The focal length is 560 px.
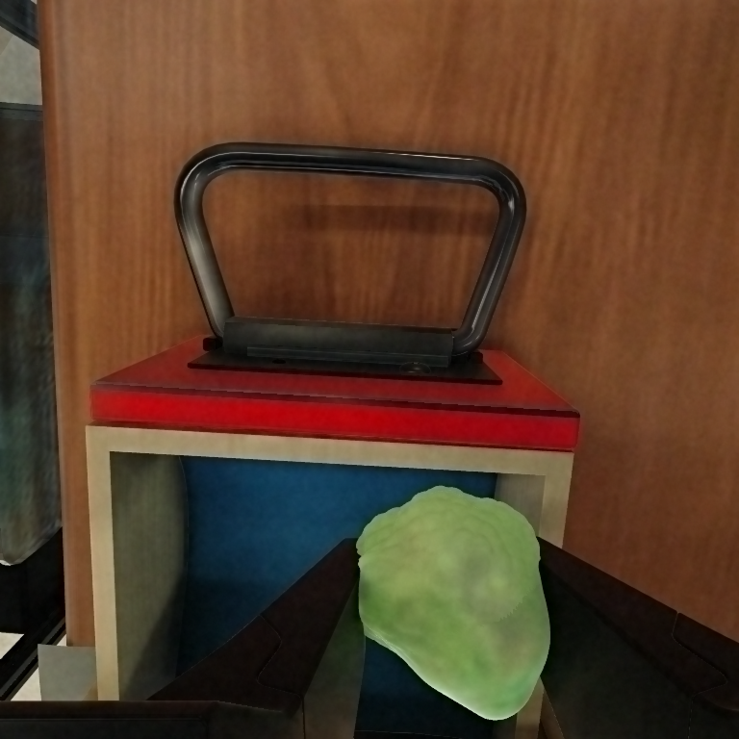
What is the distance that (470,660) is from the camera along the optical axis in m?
0.083

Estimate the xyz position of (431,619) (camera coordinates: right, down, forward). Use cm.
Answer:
(0.9, 3.7, 8.3)

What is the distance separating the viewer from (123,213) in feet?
0.664

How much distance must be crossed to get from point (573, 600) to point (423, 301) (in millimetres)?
141

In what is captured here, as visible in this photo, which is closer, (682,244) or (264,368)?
(264,368)

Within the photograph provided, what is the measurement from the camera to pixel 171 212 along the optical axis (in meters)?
0.202

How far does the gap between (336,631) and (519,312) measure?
0.520ft

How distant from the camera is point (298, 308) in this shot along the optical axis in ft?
0.682

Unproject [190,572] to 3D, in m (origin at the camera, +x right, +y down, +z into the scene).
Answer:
(-0.059, 0.066, 0.182)

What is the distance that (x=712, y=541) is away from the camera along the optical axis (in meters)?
0.223

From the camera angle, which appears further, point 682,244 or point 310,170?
point 682,244

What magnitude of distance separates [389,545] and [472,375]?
0.236 feet

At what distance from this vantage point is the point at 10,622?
17.83 inches

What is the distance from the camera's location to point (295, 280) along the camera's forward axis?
0.676 feet

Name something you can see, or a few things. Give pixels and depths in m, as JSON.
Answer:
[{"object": "drawer", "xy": [235, 404], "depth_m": 0.127}]

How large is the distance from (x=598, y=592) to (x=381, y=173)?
12.5cm

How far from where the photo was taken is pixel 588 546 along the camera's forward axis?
22.5 centimetres

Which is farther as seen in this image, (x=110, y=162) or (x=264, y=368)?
(x=110, y=162)
